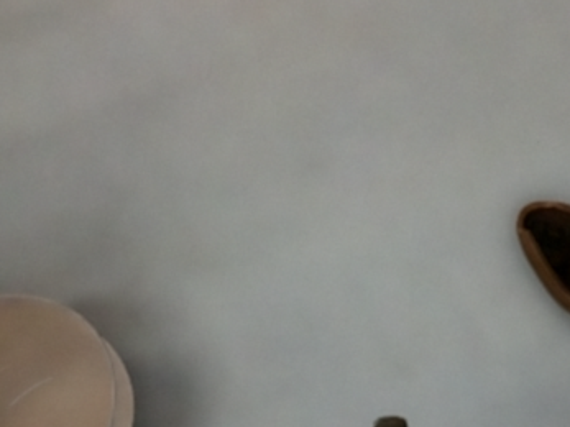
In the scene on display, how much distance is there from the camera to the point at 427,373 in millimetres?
371

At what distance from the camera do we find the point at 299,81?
1.670ft

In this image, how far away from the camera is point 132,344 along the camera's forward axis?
1.454 feet

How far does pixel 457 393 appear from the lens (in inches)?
14.15

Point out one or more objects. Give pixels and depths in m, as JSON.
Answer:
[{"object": "brown pebble shaped dish", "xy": [557, 286], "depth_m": 0.344}]

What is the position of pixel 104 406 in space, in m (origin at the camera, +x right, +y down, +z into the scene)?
(-0.111, 0.135, 0.421)

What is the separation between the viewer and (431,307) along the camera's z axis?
39.1cm

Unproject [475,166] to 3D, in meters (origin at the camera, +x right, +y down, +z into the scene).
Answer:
(0.159, -0.039, 0.431)

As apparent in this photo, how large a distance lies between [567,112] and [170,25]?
35.9 centimetres

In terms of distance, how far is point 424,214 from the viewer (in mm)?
425

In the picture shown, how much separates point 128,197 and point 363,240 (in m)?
0.189

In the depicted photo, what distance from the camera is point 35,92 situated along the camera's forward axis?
1.861 feet

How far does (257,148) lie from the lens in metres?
0.490

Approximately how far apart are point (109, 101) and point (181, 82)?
0.197 feet
